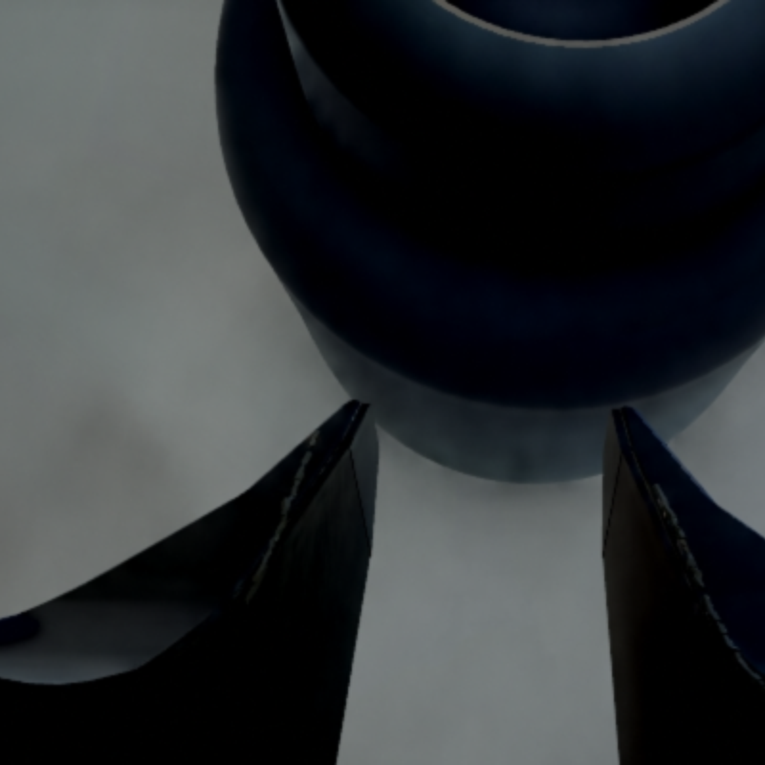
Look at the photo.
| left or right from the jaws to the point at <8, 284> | Left |
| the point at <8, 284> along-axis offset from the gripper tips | 6.4 inches |
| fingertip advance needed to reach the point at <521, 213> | 2.0 inches |
